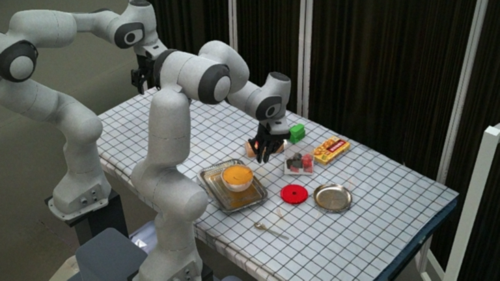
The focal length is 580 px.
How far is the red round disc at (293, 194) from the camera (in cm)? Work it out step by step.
Physical span ≈ 9.7 cm
Opposite edges: (280, 194), (307, 194)
Apparent span = 307 - 280 = 27 px
Depth = focal length × physical span / apparent span = 580 × 9.7 / 27 = 208.4 cm
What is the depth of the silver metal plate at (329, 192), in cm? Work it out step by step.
Physical span ≈ 13.9 cm
Opposite edges: (313, 197), (352, 197)
Apparent span = 352 - 313 = 39 px
Depth = focal length × physical span / apparent span = 580 × 13.9 / 39 = 206.7 cm
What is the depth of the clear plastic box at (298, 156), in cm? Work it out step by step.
Physical span ≈ 10.9 cm
Opposite edges: (298, 174), (299, 145)
Apparent span = √((299 - 298)² + (174 - 145)²) = 29 px
Depth = focal length × physical span / apparent span = 580 × 10.9 / 29 = 218.0 cm
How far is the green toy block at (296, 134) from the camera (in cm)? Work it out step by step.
Physical span ≈ 8.3 cm
Opposite edges: (294, 143), (299, 123)
Apparent span = √((299 - 294)² + (143 - 123)²) = 21 px
Depth = focal length × physical span / apparent span = 580 × 8.3 / 21 = 229.2 cm
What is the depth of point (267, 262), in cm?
184.2
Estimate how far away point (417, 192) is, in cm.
208.0
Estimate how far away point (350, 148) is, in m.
2.291
